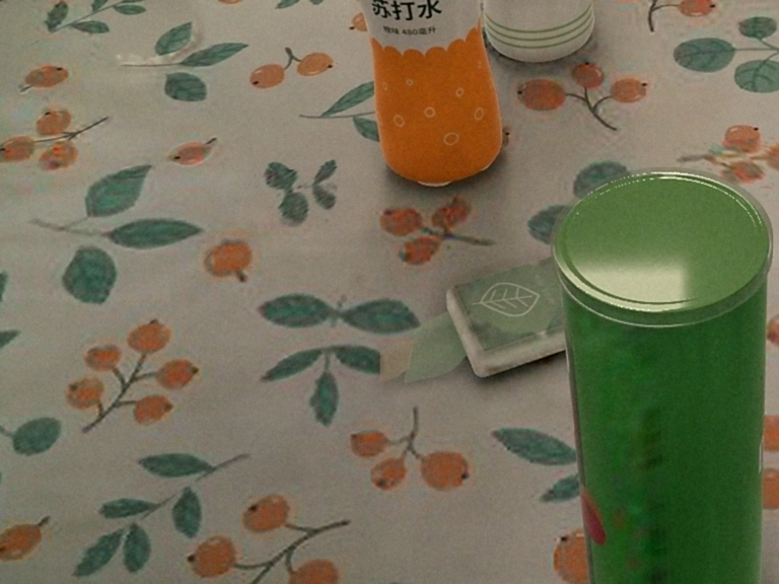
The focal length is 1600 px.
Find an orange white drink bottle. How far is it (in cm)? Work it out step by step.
Location: (447, 46)
Endpoints: (375, 96), (492, 78)
Size in the image = √((492 - 375)² + (96 - 78)²) = 118 px
Real size ≈ 6.1 cm
Distance = focal length · real size / size in the image = 1600 · 6.1 / 118 = 82.7 cm
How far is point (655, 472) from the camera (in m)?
0.526
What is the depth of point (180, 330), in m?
0.776
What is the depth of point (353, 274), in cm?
79.5
